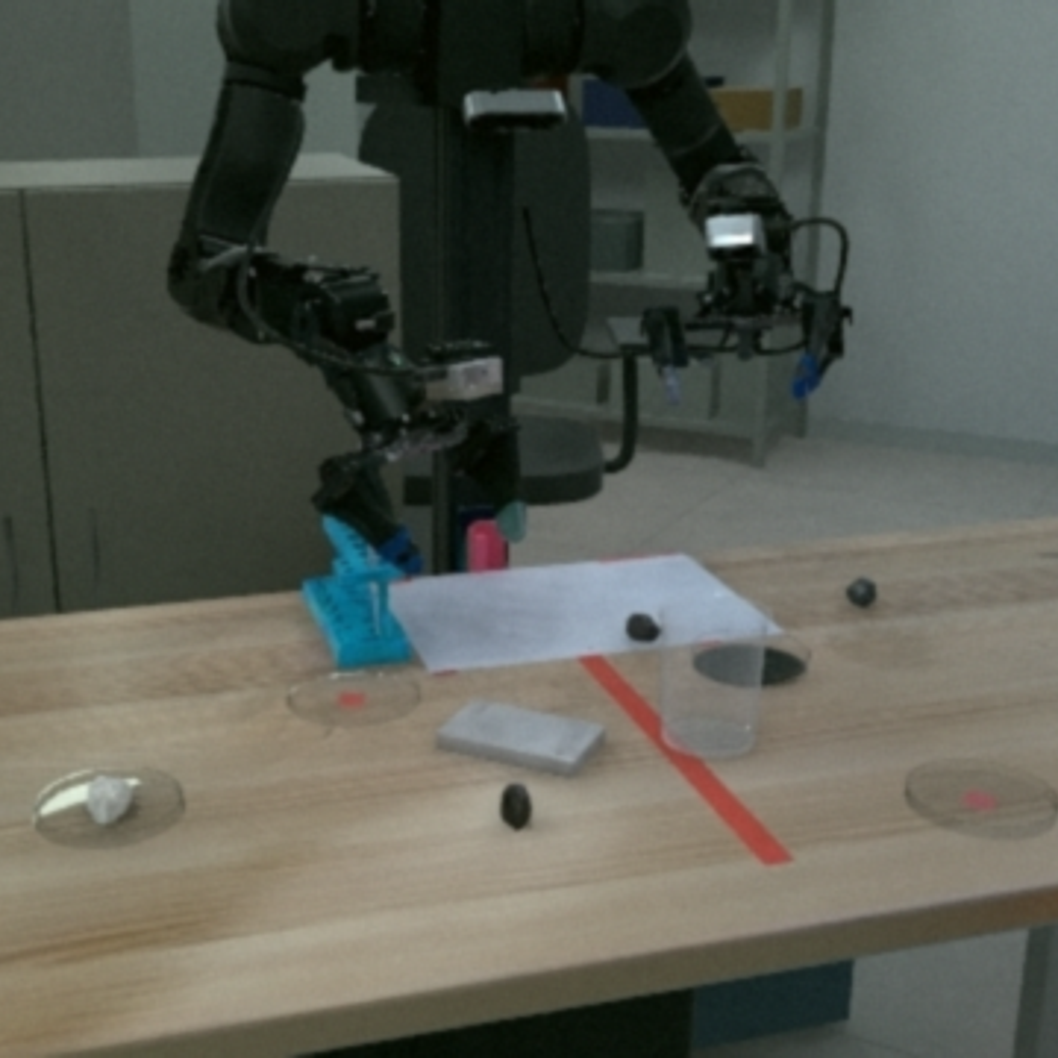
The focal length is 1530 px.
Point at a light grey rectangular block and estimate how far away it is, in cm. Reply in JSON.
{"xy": [504, 727], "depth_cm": 104.3}
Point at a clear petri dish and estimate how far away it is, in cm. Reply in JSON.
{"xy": [374, 700], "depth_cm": 111.2}
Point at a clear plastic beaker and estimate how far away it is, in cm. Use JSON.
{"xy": [703, 680], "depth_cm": 100.4}
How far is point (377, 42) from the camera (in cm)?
126.3
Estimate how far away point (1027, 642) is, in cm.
121.3
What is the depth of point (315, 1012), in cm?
76.4
